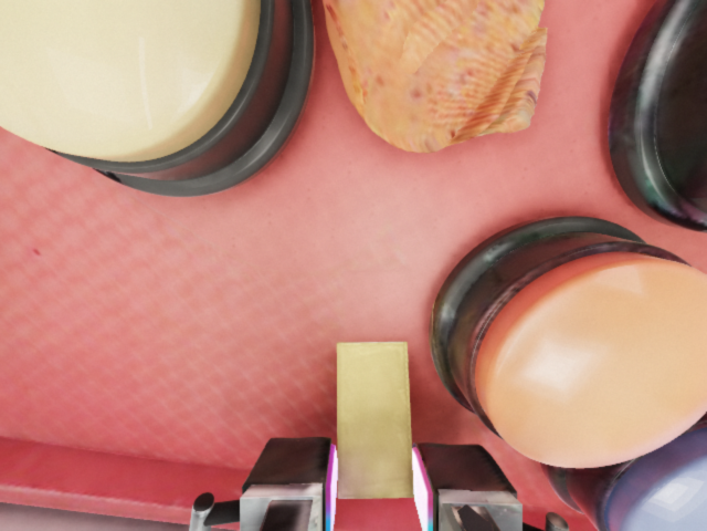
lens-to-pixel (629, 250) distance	0.07 m
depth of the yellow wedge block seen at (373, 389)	0.10 m
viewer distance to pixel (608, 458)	0.07 m
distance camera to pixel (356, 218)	0.09 m
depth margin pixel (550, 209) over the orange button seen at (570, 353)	0.03 m
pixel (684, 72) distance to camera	0.06 m
